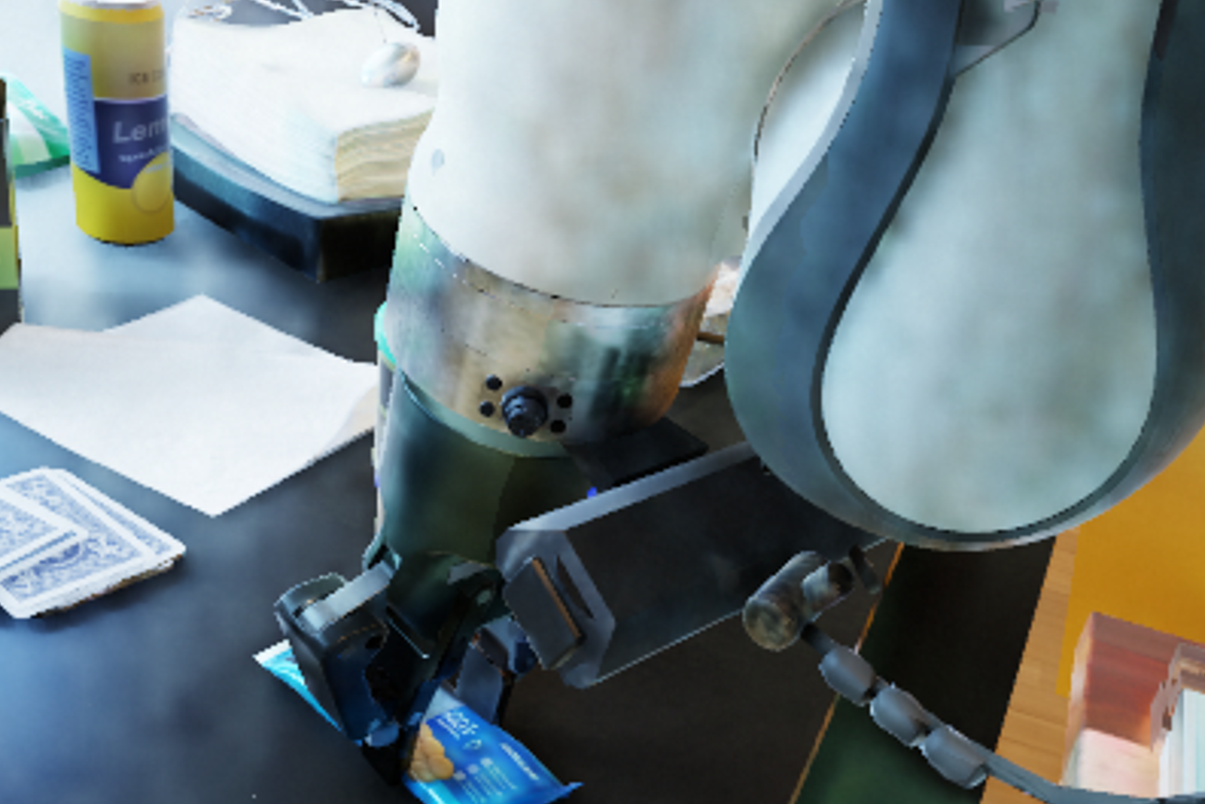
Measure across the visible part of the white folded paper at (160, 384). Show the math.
Actual size ~ 17.6 cm
Endpoints: (14, 325), (328, 454)
Size in pixels = sqrt((328 - 14)**2 + (454 - 325)**2) = 339 px
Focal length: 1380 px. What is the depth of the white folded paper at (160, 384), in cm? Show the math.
Distance from the camera = focal length * actual size / size in pixels = 1380 * 17.6 / 339 = 71.6 cm
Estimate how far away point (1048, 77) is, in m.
0.231
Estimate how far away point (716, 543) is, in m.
0.367
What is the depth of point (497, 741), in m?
0.516
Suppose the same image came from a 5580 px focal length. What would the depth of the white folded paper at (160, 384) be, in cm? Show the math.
Distance from the camera = focal length * actual size / size in pixels = 5580 * 17.6 / 339 = 289.7 cm
